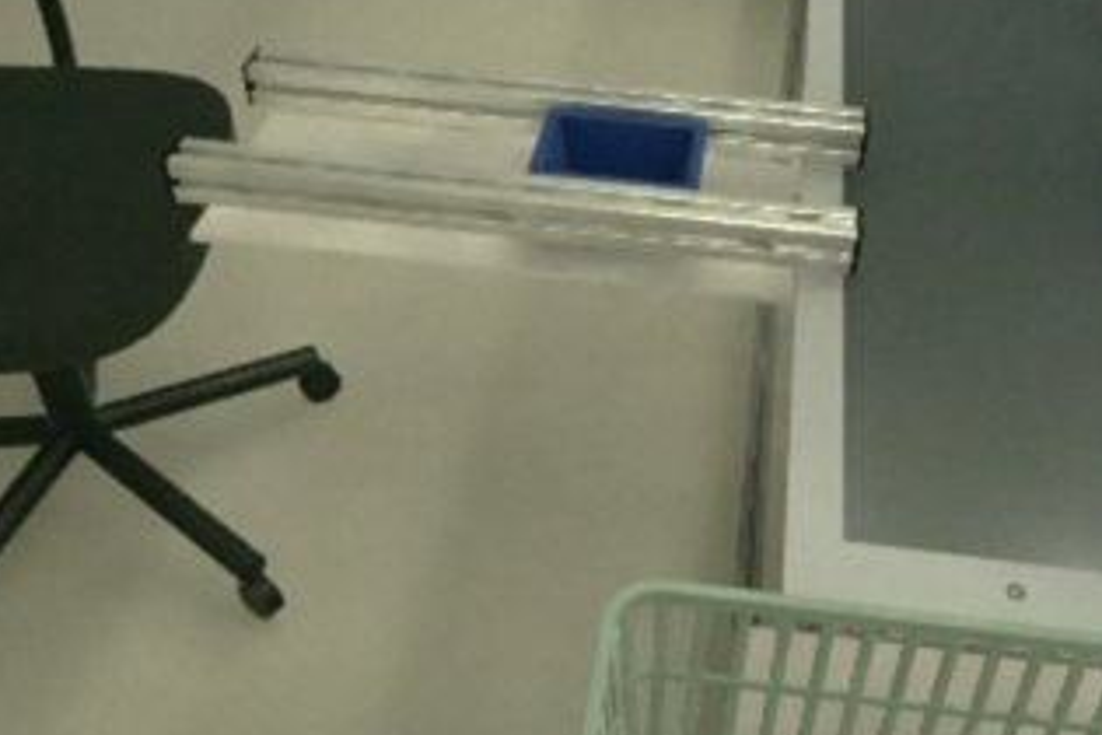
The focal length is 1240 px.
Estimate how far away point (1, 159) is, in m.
1.312
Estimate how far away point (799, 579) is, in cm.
58.4
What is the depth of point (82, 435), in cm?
149.8
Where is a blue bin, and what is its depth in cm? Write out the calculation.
Pixel: (673, 145)
Edge pixels: (535, 140), (702, 156)
Apparent span = sqrt((702 - 535)^2 + (156 - 140)^2) = 168 px
Real span ≈ 11.0 cm
Distance = focal length * real span / apparent span = 1240 * 11.0 / 168 = 81.2 cm
